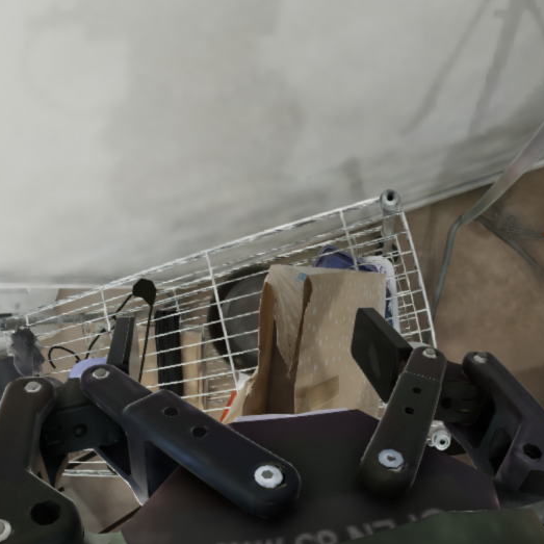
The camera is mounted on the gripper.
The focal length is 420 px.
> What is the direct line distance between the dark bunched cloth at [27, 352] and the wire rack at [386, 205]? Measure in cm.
Around 76.7 cm.
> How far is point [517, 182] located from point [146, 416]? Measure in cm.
Around 173.5 cm.
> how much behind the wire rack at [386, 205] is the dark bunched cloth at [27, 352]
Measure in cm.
Around 16.1 cm.
